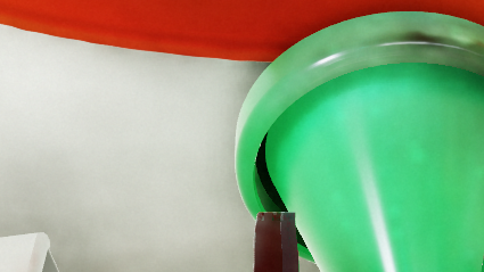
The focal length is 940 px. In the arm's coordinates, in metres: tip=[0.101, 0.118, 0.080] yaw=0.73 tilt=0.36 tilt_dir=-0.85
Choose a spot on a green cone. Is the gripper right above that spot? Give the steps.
Green cone: at (445, 181)
Going straight down, the gripper lands at: (400, 105)
Gap right in the picture ≈ 0.004 m
Gap up in the picture ≈ 0.009 m (measured in the arm's xy plane; from this camera angle, the point appears below the landing spot)
Picture right, in the arm's axes = (cos(yaw), sin(yaw)) = (cos(0.73), sin(0.73)) = (0.745, 0.667)
Picture up, in the arm's axes = (-sin(yaw), cos(yaw)) = (-0.667, 0.745)
Move = gap right · picture right + gap up · picture up = 0.004 · (0.745, 0.667) + 0.009 · (-0.667, 0.745) = (-0.003, 0.009) m
New position = tip + move = (0.101, 0.118) + (-0.003, 0.009) = (0.098, 0.127) m
Distance to move = √((-0.003)² + 0.009²) = 0.009 m
Lined up (within 0.02 m)? 0.009 < 0.02, so yes
